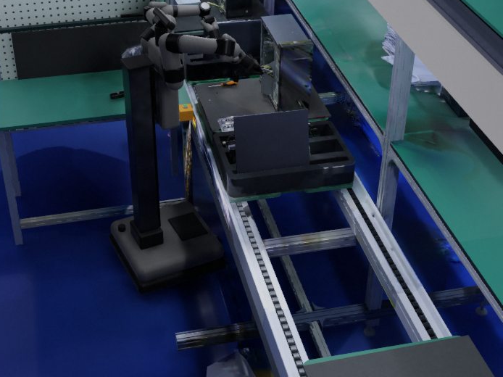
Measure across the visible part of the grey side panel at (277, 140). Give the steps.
True span ≈ 33.3 cm
Edges: (234, 145), (308, 137)
Apparent span = √((308 − 234)² + (145 − 137)²) = 74 px
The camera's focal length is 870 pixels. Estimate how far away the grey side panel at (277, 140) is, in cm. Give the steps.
Distance = focal length × true span / apparent span = 870 × 33.3 / 74 = 391.5 cm
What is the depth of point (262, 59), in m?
4.44
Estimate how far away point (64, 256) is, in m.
4.68
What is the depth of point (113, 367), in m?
4.02
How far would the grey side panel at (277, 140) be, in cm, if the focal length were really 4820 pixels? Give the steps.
Distance = focal length × true span / apparent span = 4820 × 33.3 / 74 = 2169.0 cm
